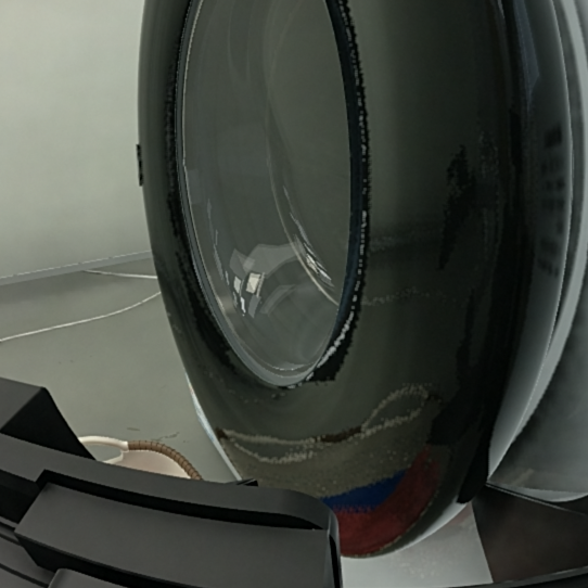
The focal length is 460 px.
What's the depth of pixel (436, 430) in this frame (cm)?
~11.0 cm
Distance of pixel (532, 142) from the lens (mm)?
~70 mm
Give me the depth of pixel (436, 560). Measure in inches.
~8.1 in
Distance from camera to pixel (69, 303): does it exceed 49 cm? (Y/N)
Y
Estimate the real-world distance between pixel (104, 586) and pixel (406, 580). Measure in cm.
~27.6 cm
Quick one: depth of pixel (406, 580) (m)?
~0.244 m
